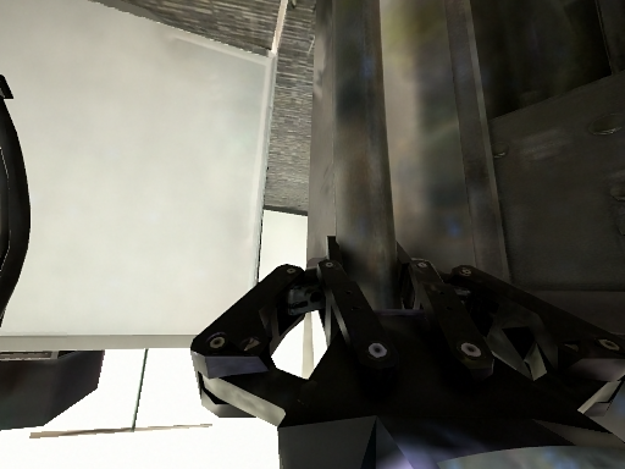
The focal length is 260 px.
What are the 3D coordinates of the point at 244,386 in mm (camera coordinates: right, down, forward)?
(-20, 44, 74)

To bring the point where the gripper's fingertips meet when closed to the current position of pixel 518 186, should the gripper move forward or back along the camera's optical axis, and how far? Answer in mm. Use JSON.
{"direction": "back", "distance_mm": 26}

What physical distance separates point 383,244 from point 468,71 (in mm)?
139

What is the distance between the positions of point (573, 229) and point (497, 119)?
77 mm

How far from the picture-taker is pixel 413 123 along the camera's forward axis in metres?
0.194

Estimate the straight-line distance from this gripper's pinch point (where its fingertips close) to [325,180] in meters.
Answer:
0.519

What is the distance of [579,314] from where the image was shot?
0.117 m

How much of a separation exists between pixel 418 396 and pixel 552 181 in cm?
13.9

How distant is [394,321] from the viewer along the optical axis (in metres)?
0.093

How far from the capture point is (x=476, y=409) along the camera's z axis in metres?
0.064

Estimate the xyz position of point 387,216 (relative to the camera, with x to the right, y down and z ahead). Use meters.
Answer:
(0.041, -0.010, 0.139)

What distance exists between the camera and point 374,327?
3.08 inches

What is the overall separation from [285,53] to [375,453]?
5.843ft

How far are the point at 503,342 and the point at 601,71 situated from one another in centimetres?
23.2

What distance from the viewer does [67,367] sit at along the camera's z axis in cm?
136.5

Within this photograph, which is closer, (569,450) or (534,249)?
(569,450)

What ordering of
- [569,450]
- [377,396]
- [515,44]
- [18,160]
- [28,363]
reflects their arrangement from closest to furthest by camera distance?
[569,450]
[377,396]
[18,160]
[515,44]
[28,363]

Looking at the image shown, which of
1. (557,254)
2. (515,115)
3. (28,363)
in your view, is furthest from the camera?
(28,363)

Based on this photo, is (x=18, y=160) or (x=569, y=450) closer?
(x=569, y=450)

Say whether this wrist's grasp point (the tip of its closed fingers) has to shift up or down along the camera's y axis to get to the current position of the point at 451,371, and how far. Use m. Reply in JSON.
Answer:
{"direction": "down", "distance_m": 0.029}

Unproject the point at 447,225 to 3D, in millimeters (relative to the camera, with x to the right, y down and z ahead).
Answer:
(86, -6, 163)

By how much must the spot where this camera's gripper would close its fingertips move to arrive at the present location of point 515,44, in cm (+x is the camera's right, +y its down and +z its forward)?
(14.5, -17.4, 5.1)

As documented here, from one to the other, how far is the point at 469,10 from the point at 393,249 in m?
0.185

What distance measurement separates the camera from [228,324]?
85mm

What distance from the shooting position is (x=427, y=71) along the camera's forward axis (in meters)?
0.194

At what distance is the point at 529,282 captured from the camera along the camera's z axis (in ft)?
0.438

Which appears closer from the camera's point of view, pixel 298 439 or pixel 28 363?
pixel 298 439
